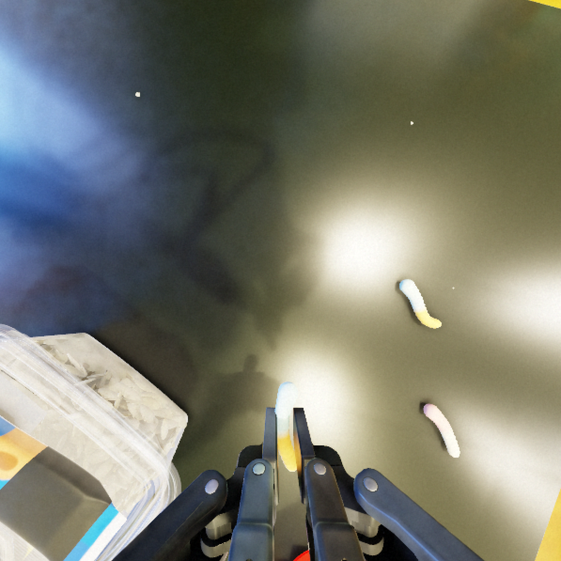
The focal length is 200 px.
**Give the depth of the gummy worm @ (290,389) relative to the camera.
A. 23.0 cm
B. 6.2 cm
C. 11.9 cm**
C

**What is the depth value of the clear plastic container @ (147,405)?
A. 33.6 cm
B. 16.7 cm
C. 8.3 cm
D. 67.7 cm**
B

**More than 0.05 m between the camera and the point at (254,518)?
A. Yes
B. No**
A

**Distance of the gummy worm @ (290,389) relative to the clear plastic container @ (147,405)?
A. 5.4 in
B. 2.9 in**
A

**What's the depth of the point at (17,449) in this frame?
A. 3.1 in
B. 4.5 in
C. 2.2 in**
B

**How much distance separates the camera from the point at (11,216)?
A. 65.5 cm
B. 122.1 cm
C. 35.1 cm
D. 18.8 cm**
D

